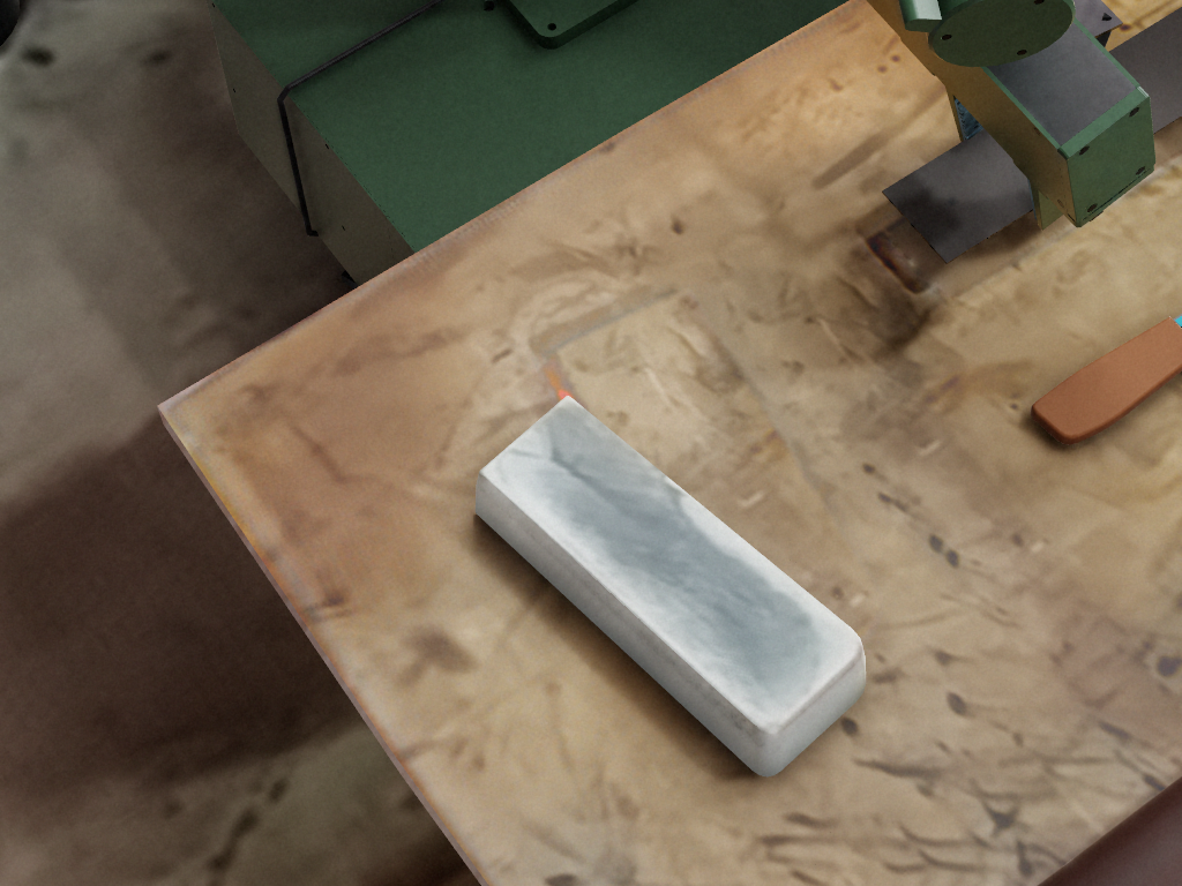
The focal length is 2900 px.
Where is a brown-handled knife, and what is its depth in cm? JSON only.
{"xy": [1115, 397], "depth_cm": 129.6}
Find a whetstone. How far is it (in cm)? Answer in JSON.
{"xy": [752, 690], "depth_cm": 120.8}
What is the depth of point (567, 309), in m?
1.340
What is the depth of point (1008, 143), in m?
1.231
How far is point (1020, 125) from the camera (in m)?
1.190
